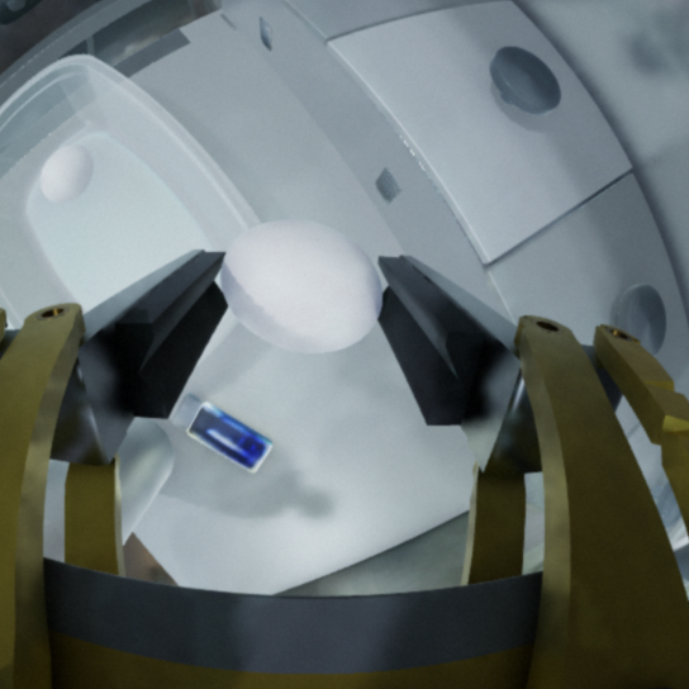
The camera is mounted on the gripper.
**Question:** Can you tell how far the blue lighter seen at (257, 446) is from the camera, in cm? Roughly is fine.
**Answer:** approximately 26 centimetres

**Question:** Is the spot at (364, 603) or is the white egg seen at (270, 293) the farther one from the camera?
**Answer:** the white egg seen at (270, 293)

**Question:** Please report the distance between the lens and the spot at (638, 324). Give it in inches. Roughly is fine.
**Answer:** approximately 7 inches

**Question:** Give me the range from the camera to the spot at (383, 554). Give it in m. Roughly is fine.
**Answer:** approximately 0.28 metres

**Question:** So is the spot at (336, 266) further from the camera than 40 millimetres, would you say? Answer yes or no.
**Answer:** yes

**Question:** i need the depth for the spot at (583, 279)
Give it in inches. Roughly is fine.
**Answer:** approximately 8 inches

